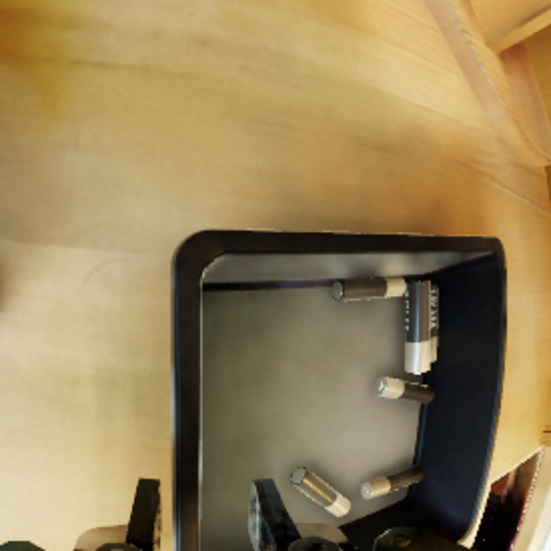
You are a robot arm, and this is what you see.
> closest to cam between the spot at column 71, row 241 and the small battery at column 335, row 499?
the spot at column 71, row 241
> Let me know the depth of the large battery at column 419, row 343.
about 199 mm
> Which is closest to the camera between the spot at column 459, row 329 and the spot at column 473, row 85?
the spot at column 459, row 329
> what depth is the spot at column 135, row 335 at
about 148 mm
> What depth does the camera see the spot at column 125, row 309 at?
about 146 mm
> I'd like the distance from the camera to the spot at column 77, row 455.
about 135 mm
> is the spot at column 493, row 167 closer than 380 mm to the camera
yes
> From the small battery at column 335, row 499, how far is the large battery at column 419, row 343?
about 90 mm
